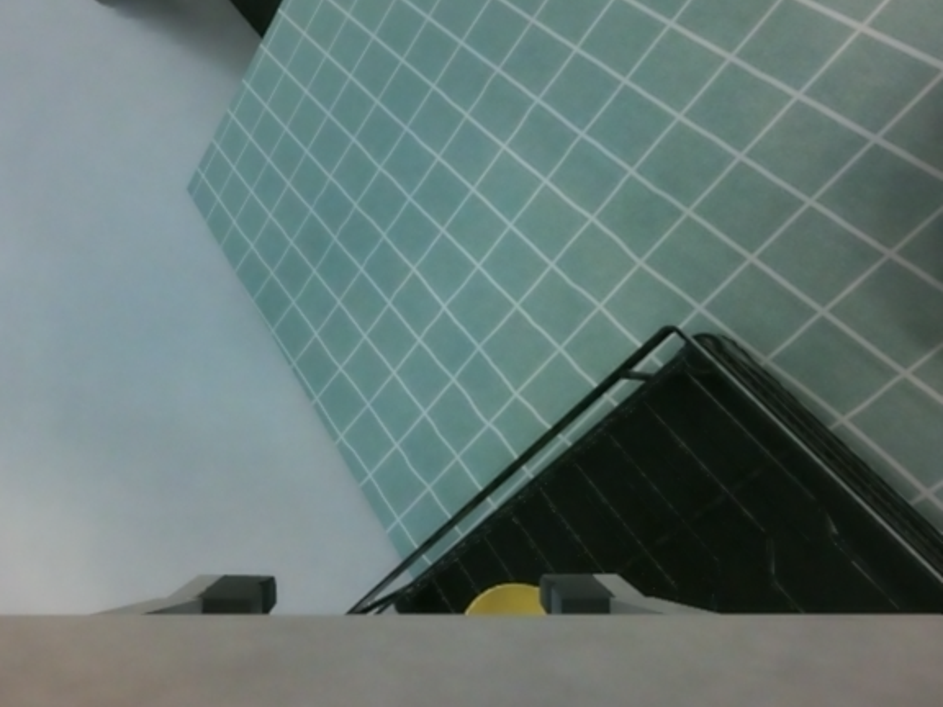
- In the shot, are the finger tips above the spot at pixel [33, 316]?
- no
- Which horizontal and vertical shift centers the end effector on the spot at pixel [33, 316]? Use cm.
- 29.0 cm to the left, 11.3 cm up
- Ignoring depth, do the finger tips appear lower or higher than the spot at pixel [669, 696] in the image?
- higher
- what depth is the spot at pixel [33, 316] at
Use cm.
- 42.2 cm
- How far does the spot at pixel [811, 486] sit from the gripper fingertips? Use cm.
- 28.4 cm
